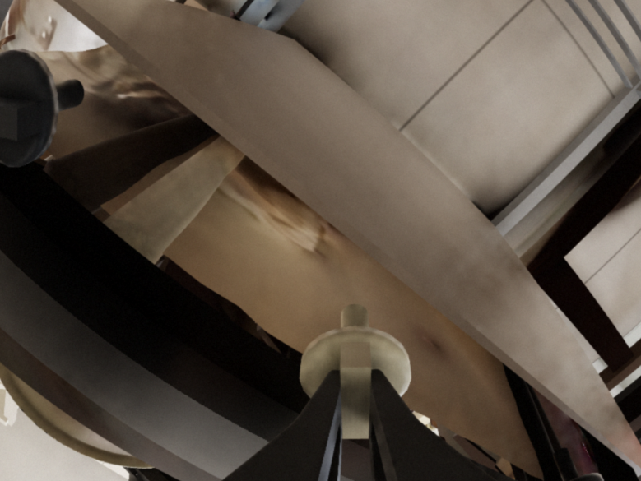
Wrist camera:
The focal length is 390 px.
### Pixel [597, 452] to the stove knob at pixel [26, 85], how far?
They're about 53.1 centimeters apart.

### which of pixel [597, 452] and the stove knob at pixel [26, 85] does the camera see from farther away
That's pixel [597, 452].

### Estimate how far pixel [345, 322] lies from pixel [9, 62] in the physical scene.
Estimated: 13.3 centimeters.

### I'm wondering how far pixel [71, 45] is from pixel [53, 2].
They're about 6.9 centimeters apart.

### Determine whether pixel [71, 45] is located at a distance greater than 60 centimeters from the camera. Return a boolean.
false

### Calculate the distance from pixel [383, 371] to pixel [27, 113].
I get 11.9 centimeters.

